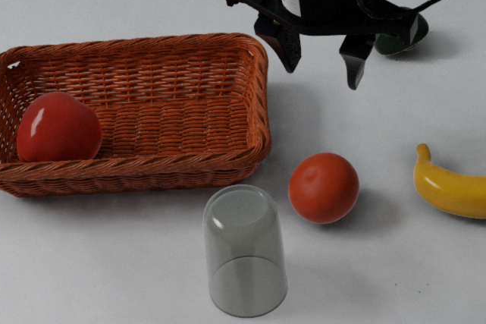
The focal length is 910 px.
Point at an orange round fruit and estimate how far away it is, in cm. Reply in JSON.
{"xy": [318, 191], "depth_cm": 78.6}
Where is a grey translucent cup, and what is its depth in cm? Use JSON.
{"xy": [249, 233], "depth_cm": 69.2}
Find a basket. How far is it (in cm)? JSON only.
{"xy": [165, 177], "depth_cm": 83.0}
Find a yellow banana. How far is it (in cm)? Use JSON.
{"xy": [472, 198], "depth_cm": 78.2}
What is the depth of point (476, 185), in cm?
78.6
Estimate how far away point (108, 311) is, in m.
0.77
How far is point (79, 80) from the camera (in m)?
0.97
